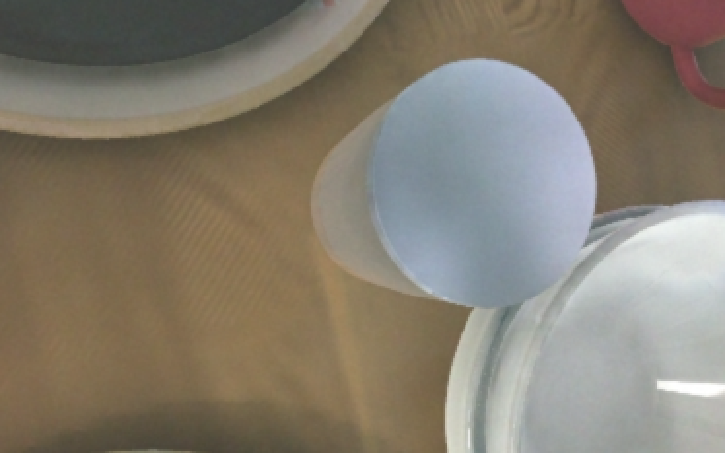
**Question:** Does the surface at (152, 407) or the surface at (502, 18) sit farther from the camera?
**Answer:** surface at (502, 18)

**Question:** What's the camera's distance to the surface at (290, 331)? In cm, please. Just the number.
**Answer:** 25.5

**Question:** distance camera the surface at (175, 261)
In cm, please. Just the number.
**Answer:** 24.4

**Question:** Tell me how far into the scene the surface at (537, 18) sits, measured from the camera. In cm, please. Just the number.
**Answer:** 29.1

**Question:** Let me know the depth of the surface at (628, 391). In cm, please. Just the number.
**Answer:** 27.7

**Question:** Depth reading at the surface at (397, 55)? In cm, please. Just the number.
**Answer:** 27.2

**Question:** I want to know how far the surface at (628, 391) is from the surface at (290, 331). In cm, please. Just the number.
**Answer:** 15.1

